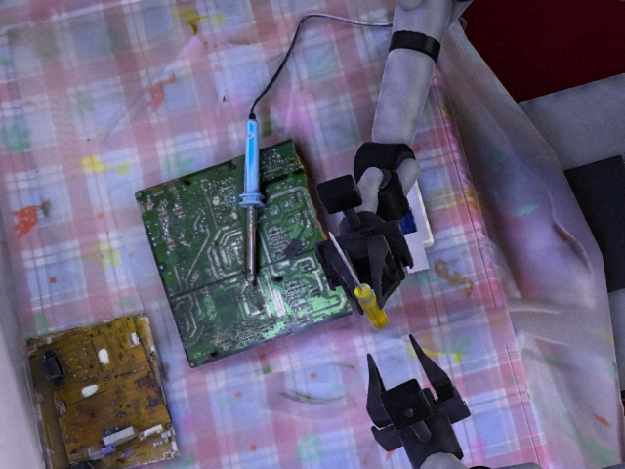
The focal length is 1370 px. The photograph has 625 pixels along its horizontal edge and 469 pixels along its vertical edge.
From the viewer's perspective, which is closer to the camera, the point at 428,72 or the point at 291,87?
the point at 428,72

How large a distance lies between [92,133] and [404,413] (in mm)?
712

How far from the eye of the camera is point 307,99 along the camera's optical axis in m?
1.890

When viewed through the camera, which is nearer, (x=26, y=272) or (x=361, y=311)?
(x=361, y=311)

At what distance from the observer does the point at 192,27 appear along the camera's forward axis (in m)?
1.931

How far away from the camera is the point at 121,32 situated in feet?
6.350

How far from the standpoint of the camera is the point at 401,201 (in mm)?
1646

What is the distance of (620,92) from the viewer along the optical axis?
2.124 meters

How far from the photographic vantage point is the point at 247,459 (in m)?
1.763

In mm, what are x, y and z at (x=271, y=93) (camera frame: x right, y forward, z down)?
(-56, 1894, -195)

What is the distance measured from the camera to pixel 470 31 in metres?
2.378

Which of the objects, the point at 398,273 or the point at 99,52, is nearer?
the point at 398,273

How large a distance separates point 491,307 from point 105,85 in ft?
2.016

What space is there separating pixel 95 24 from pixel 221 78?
0.200 metres

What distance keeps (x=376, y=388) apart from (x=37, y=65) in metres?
0.750

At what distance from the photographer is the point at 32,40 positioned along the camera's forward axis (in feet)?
6.358

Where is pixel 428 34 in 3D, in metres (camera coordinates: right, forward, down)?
(0.145, 1.713, -0.249)
